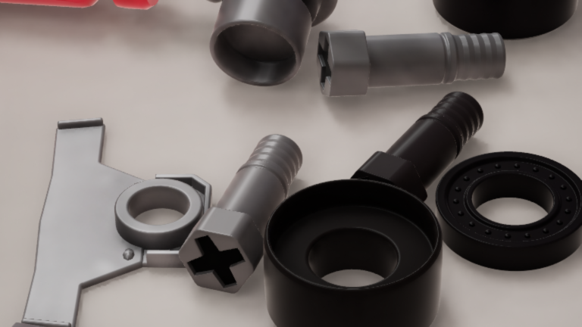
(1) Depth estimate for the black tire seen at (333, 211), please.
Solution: approximately 555 mm
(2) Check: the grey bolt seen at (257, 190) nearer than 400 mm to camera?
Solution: nope
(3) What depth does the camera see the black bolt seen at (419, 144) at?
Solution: approximately 576 mm
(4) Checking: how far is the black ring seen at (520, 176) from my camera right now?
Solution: approximately 579 mm
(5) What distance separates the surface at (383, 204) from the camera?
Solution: approximately 555 mm
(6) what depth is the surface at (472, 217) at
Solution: approximately 565 mm
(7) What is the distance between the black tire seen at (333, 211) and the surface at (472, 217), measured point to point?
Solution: approximately 39 mm
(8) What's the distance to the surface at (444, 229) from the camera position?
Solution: approximately 565 mm
